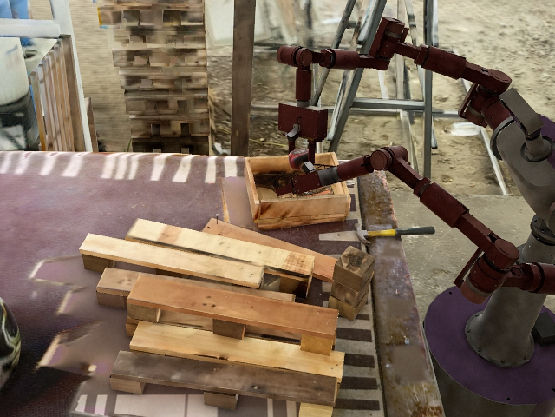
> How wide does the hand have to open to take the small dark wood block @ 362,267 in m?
0.10 m
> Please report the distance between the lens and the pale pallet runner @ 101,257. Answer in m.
1.94 m
